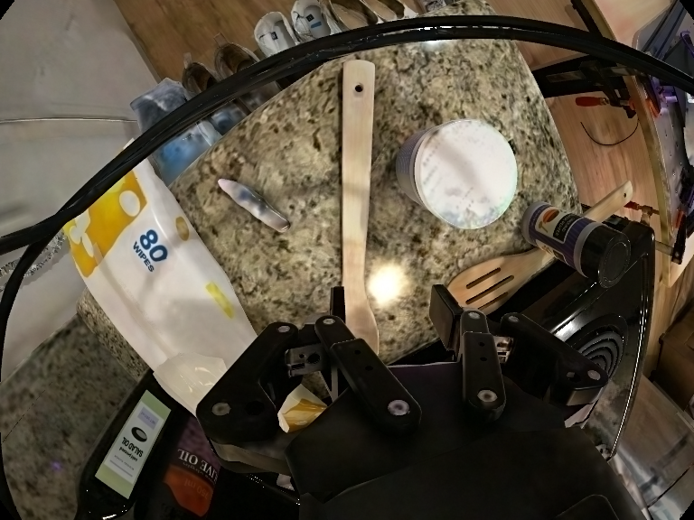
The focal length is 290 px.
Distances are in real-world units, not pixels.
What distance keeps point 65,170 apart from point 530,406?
0.673 meters

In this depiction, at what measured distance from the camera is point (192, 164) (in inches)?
8.91

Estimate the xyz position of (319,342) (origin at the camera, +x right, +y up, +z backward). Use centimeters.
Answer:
(-1.1, -3.4, -11.5)

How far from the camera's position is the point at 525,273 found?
0.257 meters

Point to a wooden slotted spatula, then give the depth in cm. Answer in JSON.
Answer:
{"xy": [514, 265], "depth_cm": 25.5}

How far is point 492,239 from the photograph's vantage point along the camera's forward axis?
0.835ft

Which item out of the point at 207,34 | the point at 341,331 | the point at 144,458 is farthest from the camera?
the point at 207,34

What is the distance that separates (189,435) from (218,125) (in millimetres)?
497

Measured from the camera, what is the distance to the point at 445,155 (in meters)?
0.149

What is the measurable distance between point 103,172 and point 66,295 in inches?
14.88

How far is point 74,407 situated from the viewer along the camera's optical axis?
7.94 inches

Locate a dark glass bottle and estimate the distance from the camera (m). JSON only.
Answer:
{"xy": [141, 421], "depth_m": 0.225}

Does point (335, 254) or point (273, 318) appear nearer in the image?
point (335, 254)

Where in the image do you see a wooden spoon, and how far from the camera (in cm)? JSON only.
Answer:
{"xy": [351, 209], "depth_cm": 23.3}

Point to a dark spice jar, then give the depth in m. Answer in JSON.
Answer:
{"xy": [539, 222], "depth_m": 0.219}

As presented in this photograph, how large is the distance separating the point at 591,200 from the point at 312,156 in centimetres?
158.9

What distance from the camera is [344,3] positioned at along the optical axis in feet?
1.459

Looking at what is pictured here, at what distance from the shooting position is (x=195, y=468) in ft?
0.736

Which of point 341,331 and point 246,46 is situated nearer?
point 341,331

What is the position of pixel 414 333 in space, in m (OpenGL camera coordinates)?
(0.069, -0.076, -0.288)

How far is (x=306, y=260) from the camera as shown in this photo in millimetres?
256
